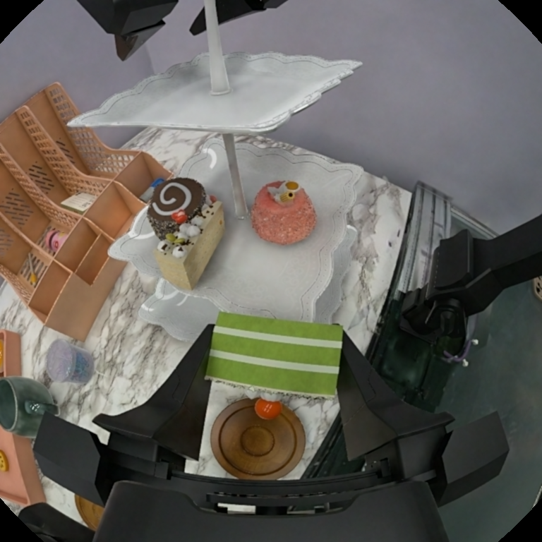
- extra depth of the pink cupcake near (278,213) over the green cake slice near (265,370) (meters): 0.079
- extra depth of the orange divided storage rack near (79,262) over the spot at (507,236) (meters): 0.164
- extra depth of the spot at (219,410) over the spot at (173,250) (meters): 0.106
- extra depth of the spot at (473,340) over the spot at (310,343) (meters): 0.165
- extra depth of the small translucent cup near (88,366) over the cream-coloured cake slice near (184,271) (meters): 0.103
